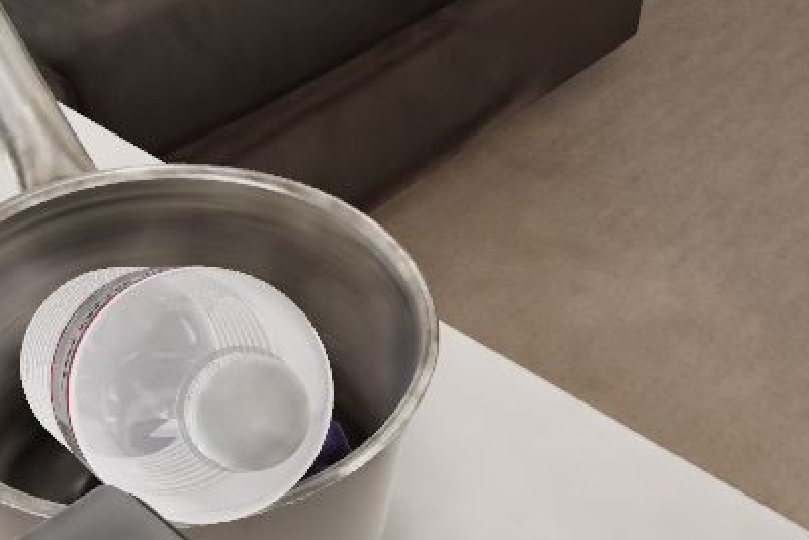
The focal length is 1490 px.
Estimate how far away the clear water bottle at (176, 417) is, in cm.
35.8
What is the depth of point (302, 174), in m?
1.585
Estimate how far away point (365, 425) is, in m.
0.508
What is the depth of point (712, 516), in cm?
51.2
